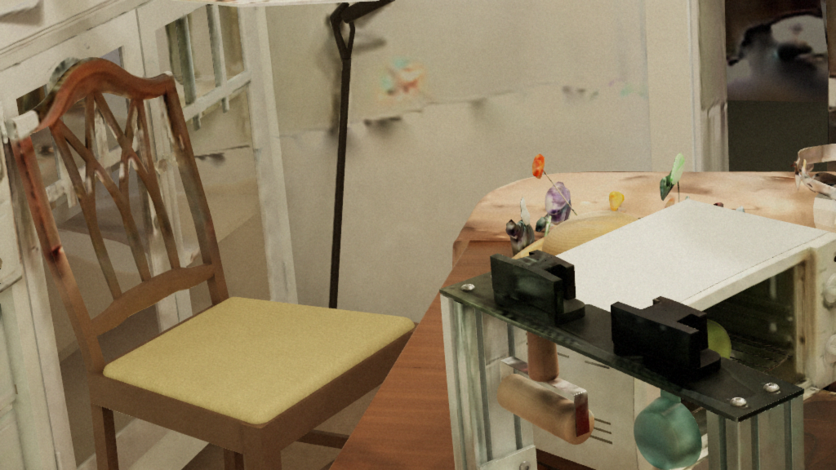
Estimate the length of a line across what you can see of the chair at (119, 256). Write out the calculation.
True span ≈ 72.0 cm
Endpoints: (11, 146), (302, 442)
Span in the image = √((302 − 11)² + (442 − 146)²) = 415 px
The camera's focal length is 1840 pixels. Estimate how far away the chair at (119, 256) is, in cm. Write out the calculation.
Distance from the camera = focal length × true span ÷ span in the image = 1840 × 72.0 ÷ 415 = 319.2 cm
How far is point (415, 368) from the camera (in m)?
2.332
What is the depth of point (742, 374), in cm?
161.1
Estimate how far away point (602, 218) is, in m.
2.425
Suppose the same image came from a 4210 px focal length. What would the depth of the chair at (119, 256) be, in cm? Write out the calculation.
Distance from the camera = focal length × true span ÷ span in the image = 4210 × 72.0 ÷ 415 = 730.4 cm
